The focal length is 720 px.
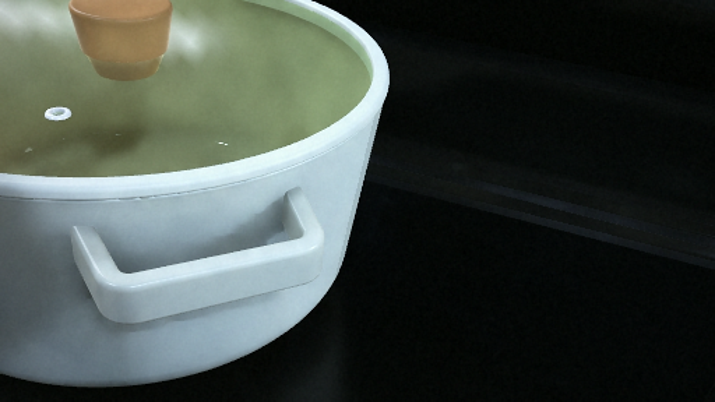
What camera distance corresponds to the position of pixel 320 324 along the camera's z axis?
371mm

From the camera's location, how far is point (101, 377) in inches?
11.47

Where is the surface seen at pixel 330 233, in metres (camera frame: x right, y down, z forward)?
(-0.012, 0.014, 0.318)

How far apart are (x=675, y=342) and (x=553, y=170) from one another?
0.14 metres

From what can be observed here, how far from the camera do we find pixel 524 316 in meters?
0.39

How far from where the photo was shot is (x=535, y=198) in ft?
1.58

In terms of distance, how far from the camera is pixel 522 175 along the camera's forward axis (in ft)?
1.60

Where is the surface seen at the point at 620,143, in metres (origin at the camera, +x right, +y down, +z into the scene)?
(0.168, -0.037, 0.459)

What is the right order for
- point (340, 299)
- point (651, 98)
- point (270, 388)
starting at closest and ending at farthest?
1. point (270, 388)
2. point (340, 299)
3. point (651, 98)

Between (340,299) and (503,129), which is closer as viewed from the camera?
(340,299)

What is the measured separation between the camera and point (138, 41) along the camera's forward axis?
0.31 m

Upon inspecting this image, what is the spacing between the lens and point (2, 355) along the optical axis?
286 mm

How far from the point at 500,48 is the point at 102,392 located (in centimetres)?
32.5

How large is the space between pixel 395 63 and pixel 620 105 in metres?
0.15

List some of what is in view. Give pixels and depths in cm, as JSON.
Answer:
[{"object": "white pot", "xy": [162, 296], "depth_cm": 22.4}]

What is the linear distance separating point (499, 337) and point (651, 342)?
83 mm

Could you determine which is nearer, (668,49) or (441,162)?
(668,49)

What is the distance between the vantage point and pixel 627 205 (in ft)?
1.54
